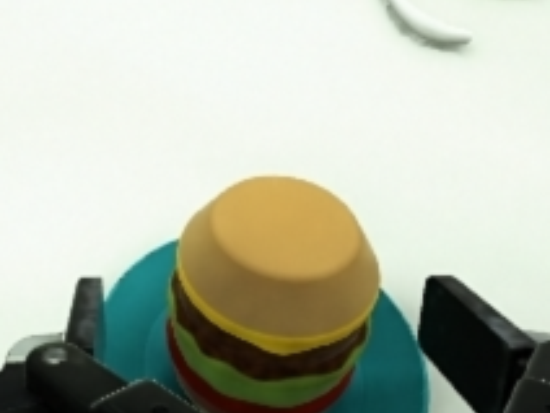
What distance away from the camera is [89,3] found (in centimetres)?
35.2

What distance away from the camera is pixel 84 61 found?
0.303m

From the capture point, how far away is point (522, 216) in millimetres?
260

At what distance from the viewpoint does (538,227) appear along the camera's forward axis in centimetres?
25.6

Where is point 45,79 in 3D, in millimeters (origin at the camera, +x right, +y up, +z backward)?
(-118, 66, -286)

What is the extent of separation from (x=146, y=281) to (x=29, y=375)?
0.088 metres

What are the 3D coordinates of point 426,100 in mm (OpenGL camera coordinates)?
(69, 52, -315)

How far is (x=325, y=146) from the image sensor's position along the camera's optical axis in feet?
0.904

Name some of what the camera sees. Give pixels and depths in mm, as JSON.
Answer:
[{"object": "toy burger", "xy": [273, 357], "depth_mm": 139}, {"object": "white curved rod", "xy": [439, 29], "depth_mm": 352}]

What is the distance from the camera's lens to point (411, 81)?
0.326 meters

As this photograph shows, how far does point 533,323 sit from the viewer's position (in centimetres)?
22.0

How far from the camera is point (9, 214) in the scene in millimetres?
215
